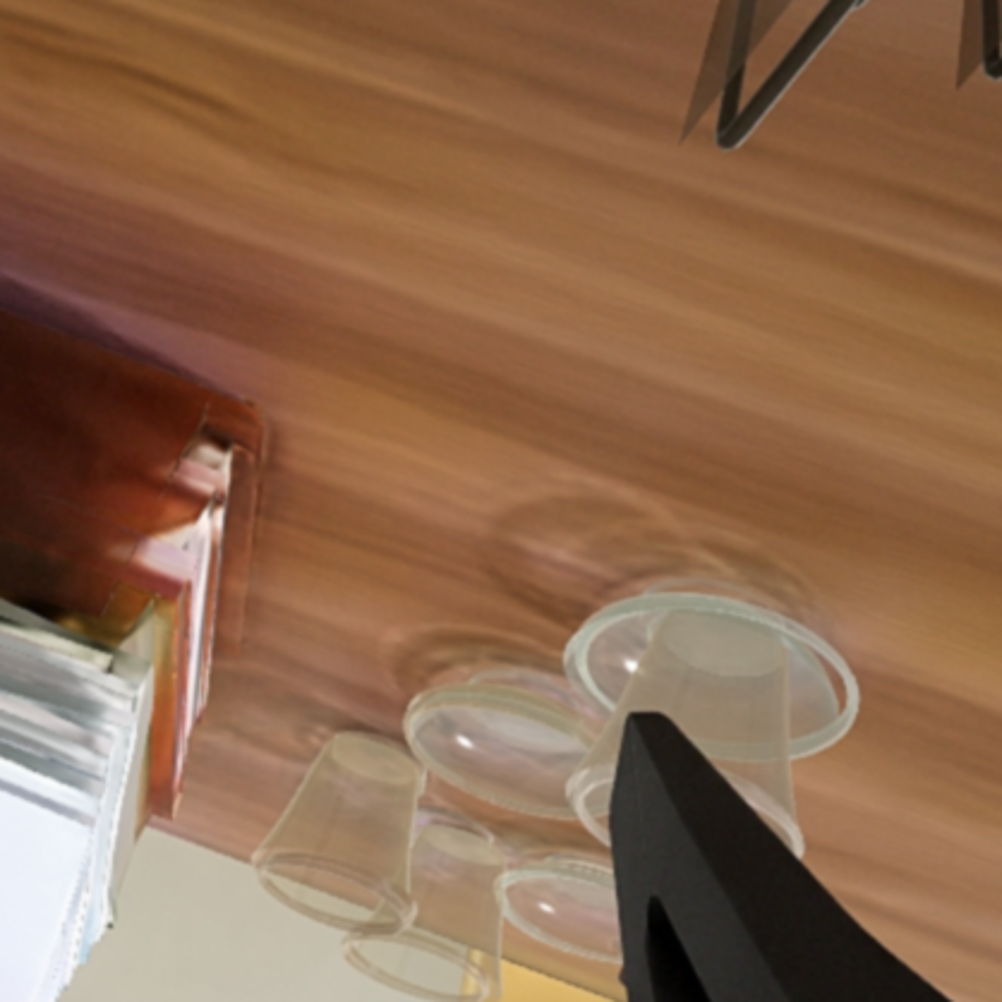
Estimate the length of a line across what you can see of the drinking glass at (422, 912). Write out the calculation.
Physical size ≈ 11.4 cm
Edge pixels: (421, 999), (425, 807)
Size in the image = √((425 - 421)² + (999 - 807)²) = 192 px
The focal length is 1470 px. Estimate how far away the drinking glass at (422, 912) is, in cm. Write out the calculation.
Depth = focal length · physical size / size in the image = 1470 · 11.4 / 192 = 87.3 cm
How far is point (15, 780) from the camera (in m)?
0.54
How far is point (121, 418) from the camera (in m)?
0.61
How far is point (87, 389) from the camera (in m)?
0.61
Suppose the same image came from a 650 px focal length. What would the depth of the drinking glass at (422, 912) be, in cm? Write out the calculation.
Depth = focal length · physical size / size in the image = 650 · 11.4 / 192 = 38.6 cm
